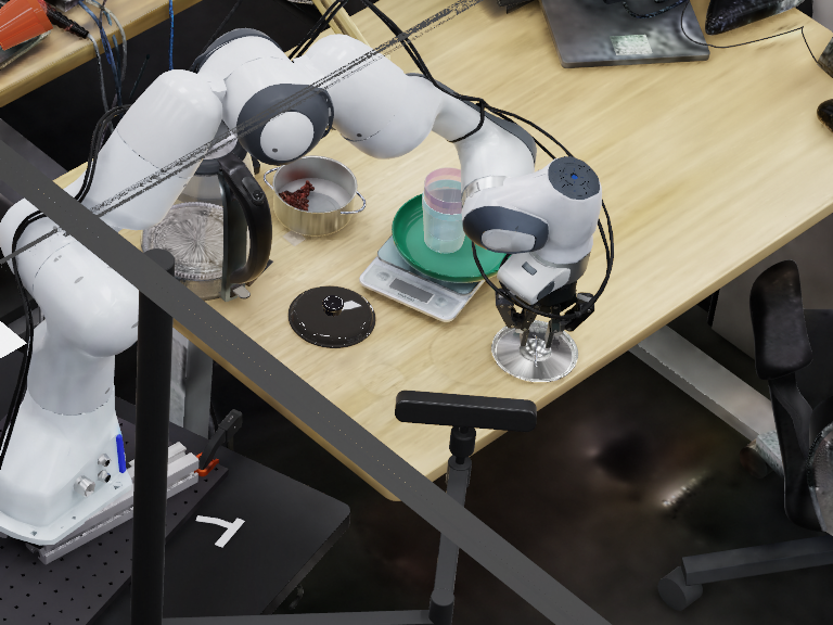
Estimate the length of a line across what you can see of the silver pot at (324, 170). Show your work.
Actual size ≈ 12.5 cm
Edge pixels: (274, 211), (356, 180)
Apparent size = √((356 - 274)² + (211 - 180)²) = 88 px
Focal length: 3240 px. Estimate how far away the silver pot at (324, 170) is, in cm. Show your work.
Distance = focal length × actual size / apparent size = 3240 × 12.5 / 88 = 460.2 cm
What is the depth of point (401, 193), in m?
4.672
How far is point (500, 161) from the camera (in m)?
4.187
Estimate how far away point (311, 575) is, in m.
5.178
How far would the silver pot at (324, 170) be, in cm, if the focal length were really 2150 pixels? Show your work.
Distance = focal length × actual size / apparent size = 2150 × 12.5 / 88 = 305.4 cm
